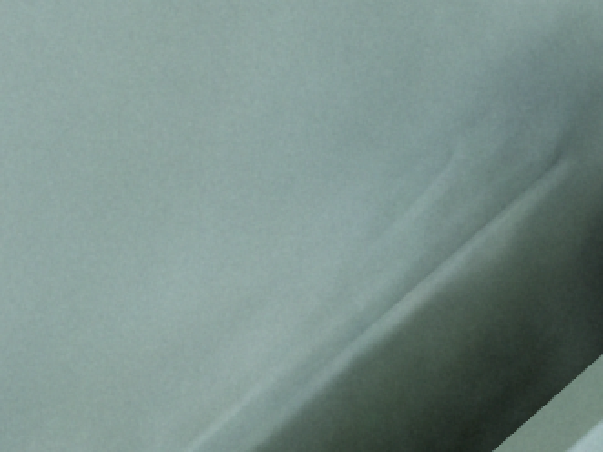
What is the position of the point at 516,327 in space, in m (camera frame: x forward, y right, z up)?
(3.014, 0.184, -0.086)

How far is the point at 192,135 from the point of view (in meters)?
2.525

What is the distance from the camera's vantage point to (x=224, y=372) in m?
2.727

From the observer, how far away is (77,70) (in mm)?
2390

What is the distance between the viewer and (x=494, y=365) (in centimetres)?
302.3

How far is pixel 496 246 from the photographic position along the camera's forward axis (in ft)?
9.563

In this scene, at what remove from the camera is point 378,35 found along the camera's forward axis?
103.18 inches

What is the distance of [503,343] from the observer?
3.014 metres

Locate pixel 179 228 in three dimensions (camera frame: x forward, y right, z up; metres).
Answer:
(2.577, -0.089, -0.002)

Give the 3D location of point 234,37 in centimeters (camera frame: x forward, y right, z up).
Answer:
(249.5, -4.7, 13.3)

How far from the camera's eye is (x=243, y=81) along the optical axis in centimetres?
253.2

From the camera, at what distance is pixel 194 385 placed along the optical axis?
2.707m
